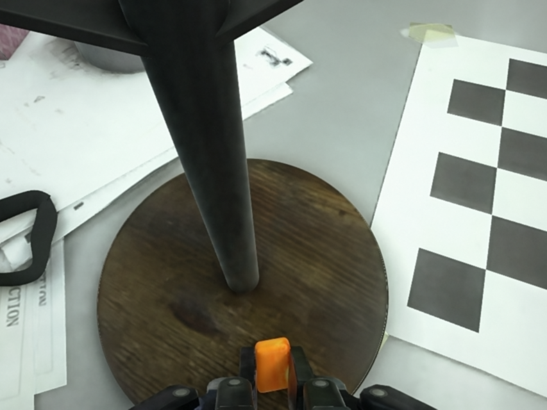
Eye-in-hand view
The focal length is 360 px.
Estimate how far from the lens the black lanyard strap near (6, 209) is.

8.9 inches.

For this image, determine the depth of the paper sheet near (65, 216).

9.3 inches.

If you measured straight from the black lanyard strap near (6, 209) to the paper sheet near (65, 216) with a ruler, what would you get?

1.4 inches.

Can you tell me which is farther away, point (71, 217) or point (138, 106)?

Point (138, 106).

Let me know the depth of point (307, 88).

11.9 inches.

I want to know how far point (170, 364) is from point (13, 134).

8.8 inches.

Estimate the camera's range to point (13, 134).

10.6 inches.

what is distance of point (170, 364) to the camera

7.3 inches.

